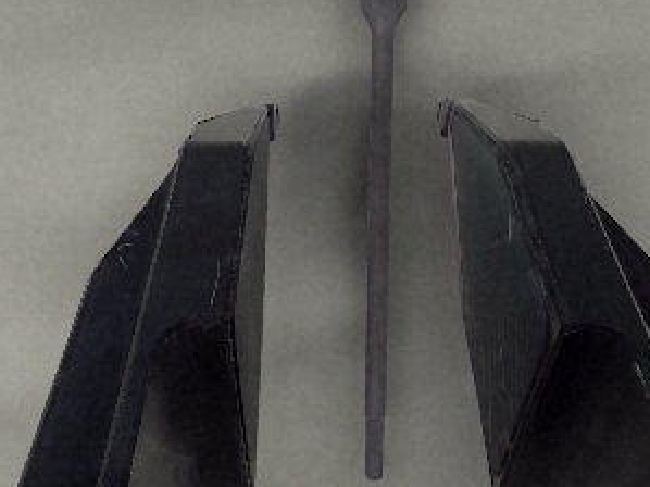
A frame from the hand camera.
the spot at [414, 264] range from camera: 118 mm
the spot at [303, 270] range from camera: 117 mm
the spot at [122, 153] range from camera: 115 mm
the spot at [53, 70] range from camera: 114 mm
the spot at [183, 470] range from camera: 66 mm
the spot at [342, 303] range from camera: 118 mm
